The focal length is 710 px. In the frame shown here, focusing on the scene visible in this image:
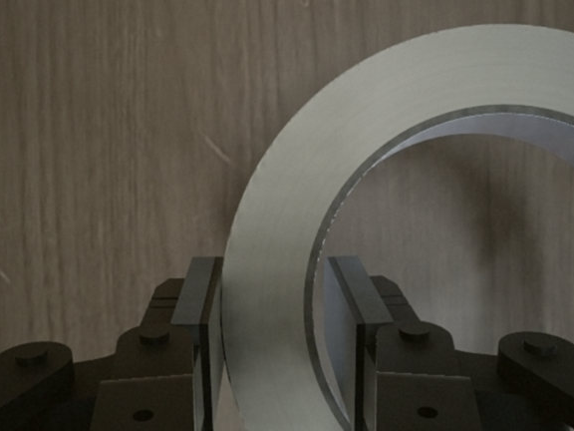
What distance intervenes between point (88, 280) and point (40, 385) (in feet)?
0.50

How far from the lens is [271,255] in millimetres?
143

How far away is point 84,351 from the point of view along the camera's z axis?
0.814ft

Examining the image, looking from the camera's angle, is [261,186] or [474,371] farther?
[261,186]

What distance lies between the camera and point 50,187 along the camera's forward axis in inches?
9.83

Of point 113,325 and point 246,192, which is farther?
point 113,325

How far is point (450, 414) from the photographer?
0.275 feet

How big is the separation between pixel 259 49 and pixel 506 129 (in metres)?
0.12

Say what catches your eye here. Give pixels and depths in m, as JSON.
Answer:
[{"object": "cream masking tape", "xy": [288, 206], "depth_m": 0.144}]

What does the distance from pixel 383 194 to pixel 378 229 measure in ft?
0.04

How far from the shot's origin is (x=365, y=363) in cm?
12.2

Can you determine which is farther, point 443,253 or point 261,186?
point 443,253

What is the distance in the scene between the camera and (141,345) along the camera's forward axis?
111 mm

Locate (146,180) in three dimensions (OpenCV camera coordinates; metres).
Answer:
(-0.050, -0.013, 0.250)

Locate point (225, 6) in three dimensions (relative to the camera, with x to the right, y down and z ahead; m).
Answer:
(-0.022, -0.075, 0.252)

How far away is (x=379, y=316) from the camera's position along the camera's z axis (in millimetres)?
123

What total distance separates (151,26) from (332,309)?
14.8 cm

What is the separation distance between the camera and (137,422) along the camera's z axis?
0.270 feet
